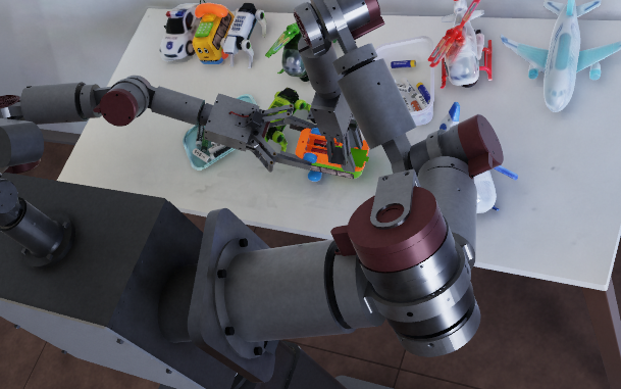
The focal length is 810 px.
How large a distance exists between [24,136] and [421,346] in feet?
1.495

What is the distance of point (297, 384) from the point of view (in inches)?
53.54

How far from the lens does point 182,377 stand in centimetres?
98.7

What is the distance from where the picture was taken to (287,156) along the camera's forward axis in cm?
147.5

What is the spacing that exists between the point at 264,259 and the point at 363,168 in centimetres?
64.3

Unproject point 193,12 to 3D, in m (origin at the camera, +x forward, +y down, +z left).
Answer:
(1.861, -0.419, 0.271)

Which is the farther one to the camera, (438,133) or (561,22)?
(561,22)

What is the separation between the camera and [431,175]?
3.308 feet

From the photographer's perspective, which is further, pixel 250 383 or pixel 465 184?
pixel 250 383

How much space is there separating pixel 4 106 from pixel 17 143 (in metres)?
0.744

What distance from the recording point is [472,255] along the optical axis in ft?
3.061

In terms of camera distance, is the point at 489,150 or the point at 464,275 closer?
the point at 464,275

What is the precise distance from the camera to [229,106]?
1.491 m

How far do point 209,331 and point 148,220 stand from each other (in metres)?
0.151

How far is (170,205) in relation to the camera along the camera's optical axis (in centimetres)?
92.4

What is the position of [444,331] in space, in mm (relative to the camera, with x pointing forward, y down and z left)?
(824, 140, -136)

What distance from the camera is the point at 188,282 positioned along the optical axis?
0.919 m
